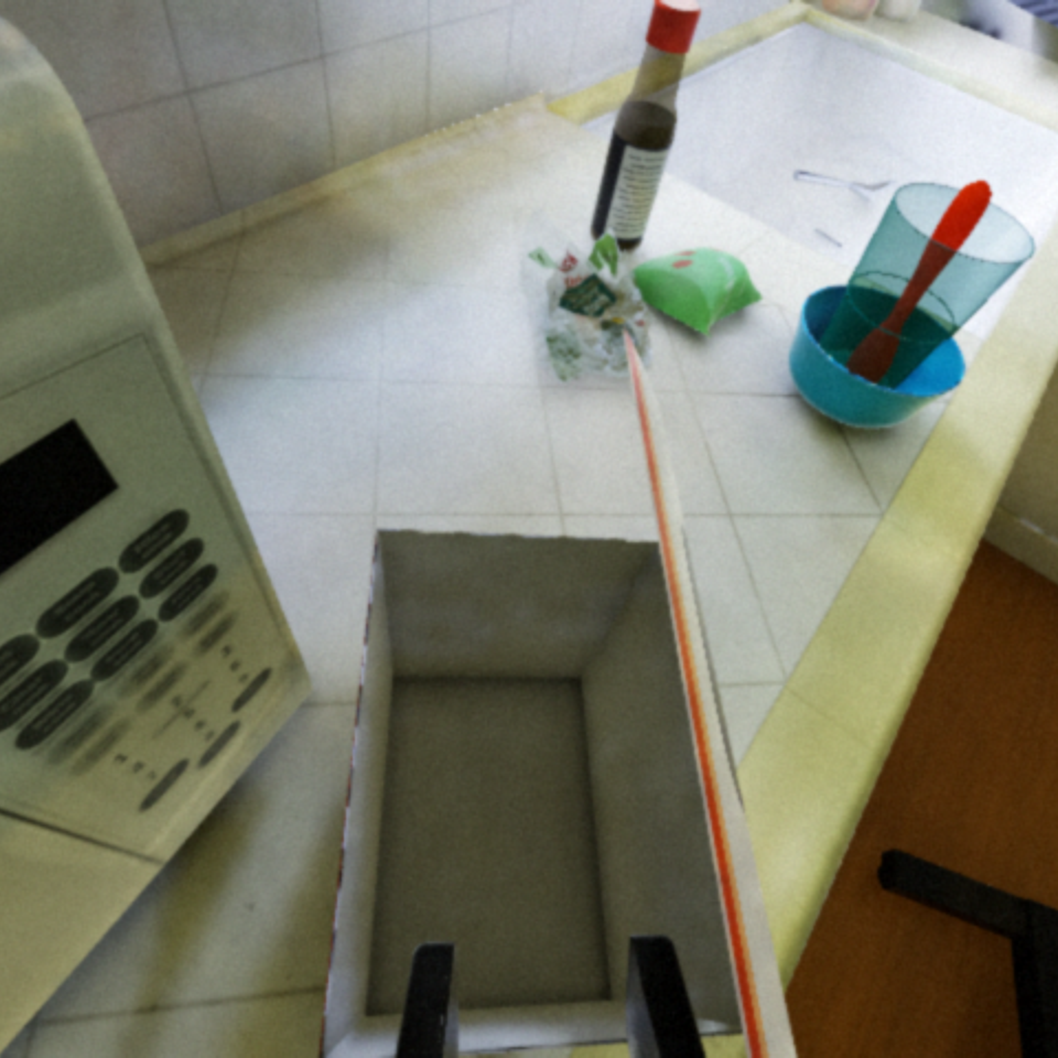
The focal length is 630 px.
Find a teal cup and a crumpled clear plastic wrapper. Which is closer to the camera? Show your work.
Teal cup: at (915, 309), depth ~ 39.2 cm
Crumpled clear plastic wrapper: at (585, 316), depth ~ 45.1 cm
Comparison: 39.2 < 45.1
Closer: teal cup
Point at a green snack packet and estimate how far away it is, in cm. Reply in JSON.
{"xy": [697, 292], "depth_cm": 49.4}
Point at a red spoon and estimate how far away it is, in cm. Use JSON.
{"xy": [968, 217], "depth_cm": 40.5}
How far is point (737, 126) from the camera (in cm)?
100.0
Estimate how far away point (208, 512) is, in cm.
14.8
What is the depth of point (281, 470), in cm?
36.5
